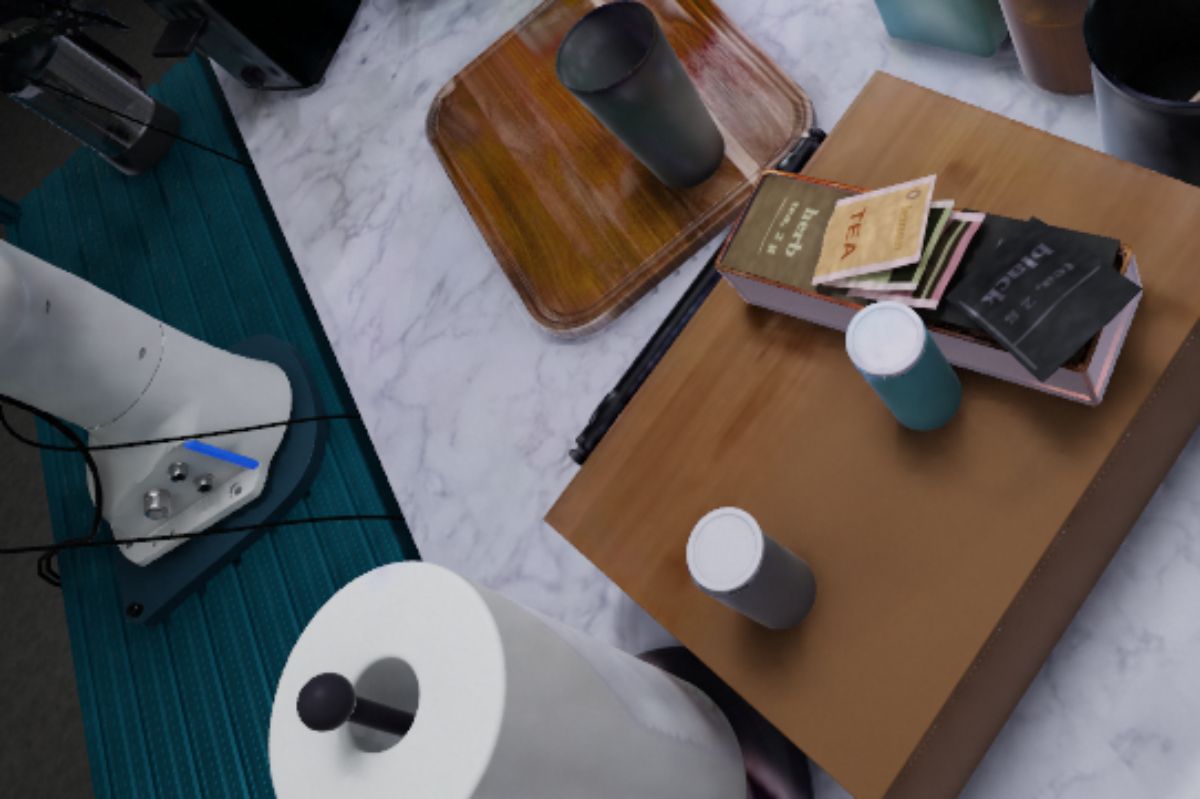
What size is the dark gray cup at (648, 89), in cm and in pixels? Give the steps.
Actual span: about 17.2 cm
Endpoints: (579, 20), (721, 162)
Span in the image = sqrt((721 - 579)^2 + (162 - 20)^2) = 201 px
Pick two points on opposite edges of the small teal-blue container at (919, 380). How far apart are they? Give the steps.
Actual span: about 4.2 cm
Endpoints: (884, 402), (948, 363)
Span in the image = sqrt((948 - 884)^2 + (402 - 363)^2) = 75 px
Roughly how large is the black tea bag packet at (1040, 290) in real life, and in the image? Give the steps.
Actual span: about 7.3 cm
Endpoints: (995, 250), (1091, 336)
Span in the image = sqrt((1091 - 995)^2 + (336 - 250)^2) = 129 px
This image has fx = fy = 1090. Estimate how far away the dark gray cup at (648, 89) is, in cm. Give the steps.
Distance from the camera = focal length * actual span / span in the image = 1090 * 17.2 / 201 = 93.3 cm
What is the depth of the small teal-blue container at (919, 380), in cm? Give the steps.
Distance from the camera = focal length * actual span / span in the image = 1090 * 4.2 / 75 = 61.0 cm
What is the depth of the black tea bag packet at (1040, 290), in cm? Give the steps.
Distance from the camera = focal length * actual span / span in the image = 1090 * 7.3 / 129 = 61.7 cm
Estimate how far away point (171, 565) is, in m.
1.038
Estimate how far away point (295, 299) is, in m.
1.168
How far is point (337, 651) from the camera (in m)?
0.547
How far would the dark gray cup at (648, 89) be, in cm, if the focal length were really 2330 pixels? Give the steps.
Distance from the camera = focal length * actual span / span in the image = 2330 * 17.2 / 201 = 199.4 cm
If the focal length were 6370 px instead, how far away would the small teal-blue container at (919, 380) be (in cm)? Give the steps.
Distance from the camera = focal length * actual span / span in the image = 6370 * 4.2 / 75 = 356.7 cm
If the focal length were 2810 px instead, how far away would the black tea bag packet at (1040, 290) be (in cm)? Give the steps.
Distance from the camera = focal length * actual span / span in the image = 2810 * 7.3 / 129 = 159.0 cm
